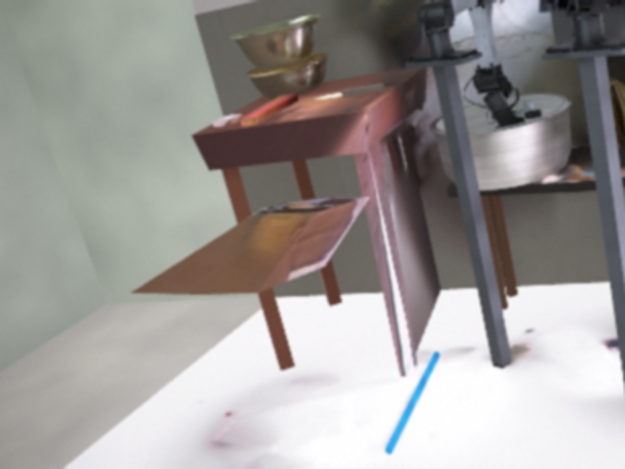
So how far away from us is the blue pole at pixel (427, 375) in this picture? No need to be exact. Roughly 2.5 m.
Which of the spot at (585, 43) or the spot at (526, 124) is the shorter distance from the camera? The spot at (585, 43).
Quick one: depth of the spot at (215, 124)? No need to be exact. Roughly 2.6 m.
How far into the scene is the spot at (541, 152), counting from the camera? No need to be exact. Roughly 2.3 m.
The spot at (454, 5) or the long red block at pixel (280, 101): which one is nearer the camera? The spot at (454, 5).
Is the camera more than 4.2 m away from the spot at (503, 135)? No.
